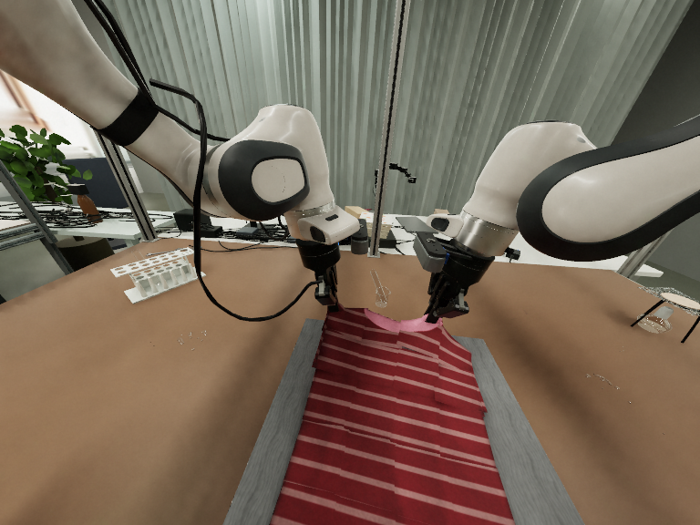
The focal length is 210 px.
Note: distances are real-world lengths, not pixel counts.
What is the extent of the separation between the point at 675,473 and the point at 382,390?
545mm

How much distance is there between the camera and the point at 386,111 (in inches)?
29.75

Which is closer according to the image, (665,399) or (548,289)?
(665,399)

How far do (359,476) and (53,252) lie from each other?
1.875 meters

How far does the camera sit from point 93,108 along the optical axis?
8.07 inches

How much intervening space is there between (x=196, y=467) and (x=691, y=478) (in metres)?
0.866

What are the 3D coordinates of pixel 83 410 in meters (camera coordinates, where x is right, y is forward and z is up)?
(-0.528, 0.416, -0.293)

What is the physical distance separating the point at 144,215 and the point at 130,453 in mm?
1060

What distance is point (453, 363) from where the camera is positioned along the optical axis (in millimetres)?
435

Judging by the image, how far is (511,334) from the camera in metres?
0.645

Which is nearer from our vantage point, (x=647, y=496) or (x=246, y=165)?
(x=246, y=165)

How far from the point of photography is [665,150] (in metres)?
0.155

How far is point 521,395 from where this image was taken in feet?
1.596

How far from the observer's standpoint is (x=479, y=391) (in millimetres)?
406

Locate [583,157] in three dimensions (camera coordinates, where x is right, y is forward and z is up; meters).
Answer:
(0.206, 0.186, 0.093)

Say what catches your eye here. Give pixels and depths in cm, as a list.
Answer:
- white test tube rack (185, 269): 82.6 cm
- beige disc (687, 301): 63.7 cm
- transparent container (652, 320): 67.6 cm
- board (546, 496): 29.2 cm

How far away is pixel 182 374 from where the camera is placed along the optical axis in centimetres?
48.9
